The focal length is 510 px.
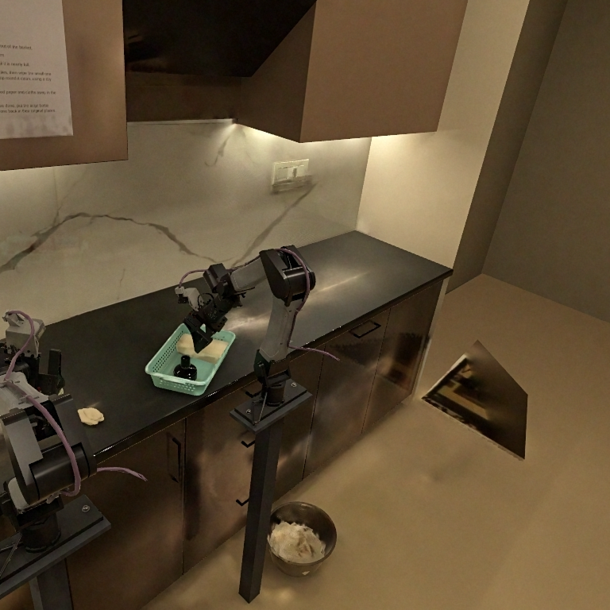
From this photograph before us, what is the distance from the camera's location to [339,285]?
210.1 centimetres

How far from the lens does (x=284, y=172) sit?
2.116 metres

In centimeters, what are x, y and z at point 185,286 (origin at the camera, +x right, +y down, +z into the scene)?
(-45.0, -7.0, 192.7)

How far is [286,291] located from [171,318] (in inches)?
27.29

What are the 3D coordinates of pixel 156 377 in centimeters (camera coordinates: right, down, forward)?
(-40.0, 19.5, 137.3)

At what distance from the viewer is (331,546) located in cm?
187.8

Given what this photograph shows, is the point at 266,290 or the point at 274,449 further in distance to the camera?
the point at 266,290

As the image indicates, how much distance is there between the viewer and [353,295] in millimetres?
2040

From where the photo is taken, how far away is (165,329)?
165.3 cm

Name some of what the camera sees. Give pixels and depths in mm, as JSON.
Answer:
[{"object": "white wall socket", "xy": [281, 172], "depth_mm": 2102}, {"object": "mint-green plastic basket", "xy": [187, 388], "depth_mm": 1367}]

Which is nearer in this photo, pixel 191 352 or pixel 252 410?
pixel 252 410

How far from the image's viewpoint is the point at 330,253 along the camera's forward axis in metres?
2.389

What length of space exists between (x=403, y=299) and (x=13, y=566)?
159.0 centimetres

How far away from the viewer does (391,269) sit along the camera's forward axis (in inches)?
91.13

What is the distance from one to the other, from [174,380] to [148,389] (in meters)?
0.097

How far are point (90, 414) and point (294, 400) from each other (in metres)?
0.520

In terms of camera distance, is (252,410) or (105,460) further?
(252,410)

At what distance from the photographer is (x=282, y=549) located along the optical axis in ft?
6.156
